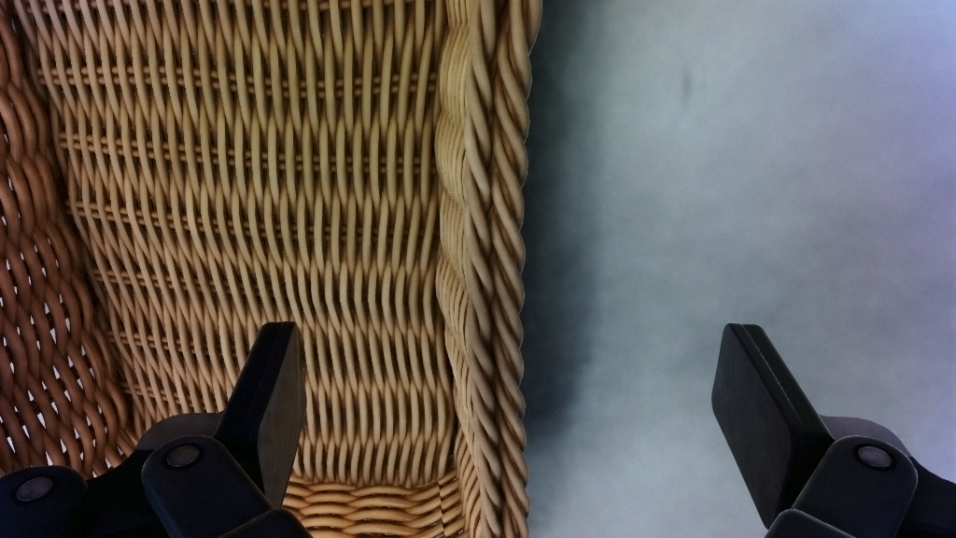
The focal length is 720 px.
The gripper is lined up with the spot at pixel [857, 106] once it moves 10.9 centimeters right and 3.0 centimeters up.
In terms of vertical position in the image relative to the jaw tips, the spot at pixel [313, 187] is further up.
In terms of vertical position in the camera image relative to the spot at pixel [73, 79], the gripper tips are further down.
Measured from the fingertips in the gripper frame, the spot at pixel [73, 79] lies 13.8 centimeters left, 3.4 centimeters up and 9.6 centimeters forward.
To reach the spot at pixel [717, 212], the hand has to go right.
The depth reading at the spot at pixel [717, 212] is 23.9 centimeters.
